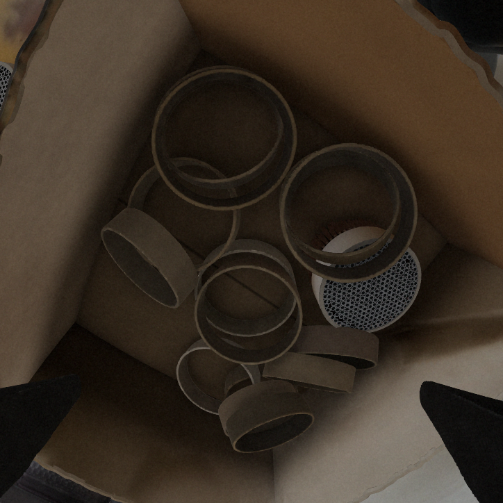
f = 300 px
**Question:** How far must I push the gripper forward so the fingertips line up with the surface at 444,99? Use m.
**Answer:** 0.019 m more.

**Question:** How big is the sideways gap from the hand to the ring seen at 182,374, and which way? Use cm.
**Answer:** 9.2 cm to the left, roughly.

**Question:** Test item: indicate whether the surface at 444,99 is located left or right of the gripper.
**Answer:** Hmm, right.

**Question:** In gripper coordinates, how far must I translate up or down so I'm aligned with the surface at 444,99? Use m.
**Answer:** The up/down offset of the surface at 444,99 from the tool axis, in the gripper's frame, is 0.102 m up.

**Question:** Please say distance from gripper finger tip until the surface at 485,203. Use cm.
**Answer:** 16.2 cm from the fingertips.

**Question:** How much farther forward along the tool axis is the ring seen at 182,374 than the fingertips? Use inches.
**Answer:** Estimated 8.8 in.

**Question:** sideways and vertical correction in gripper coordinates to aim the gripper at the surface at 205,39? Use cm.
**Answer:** You'd move 3.8 cm to the left and 18.6 cm up.

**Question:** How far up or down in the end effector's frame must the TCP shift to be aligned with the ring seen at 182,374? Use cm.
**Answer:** You'd move 10.6 cm down.

